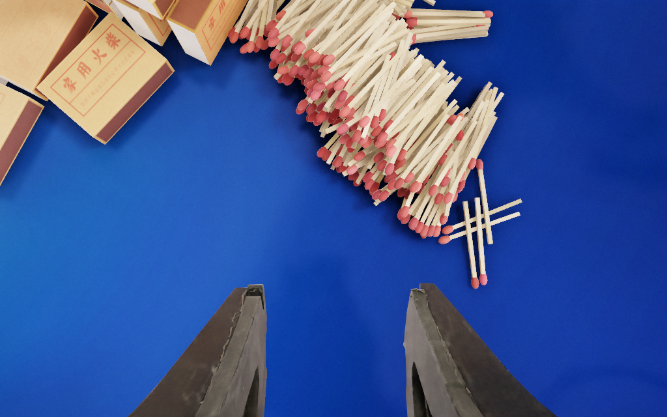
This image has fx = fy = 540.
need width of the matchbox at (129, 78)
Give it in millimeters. ~49 mm
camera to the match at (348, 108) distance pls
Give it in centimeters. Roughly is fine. ~23 cm
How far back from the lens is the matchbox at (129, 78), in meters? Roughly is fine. ~0.25 m
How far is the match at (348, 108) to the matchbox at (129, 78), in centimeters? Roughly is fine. ~10 cm
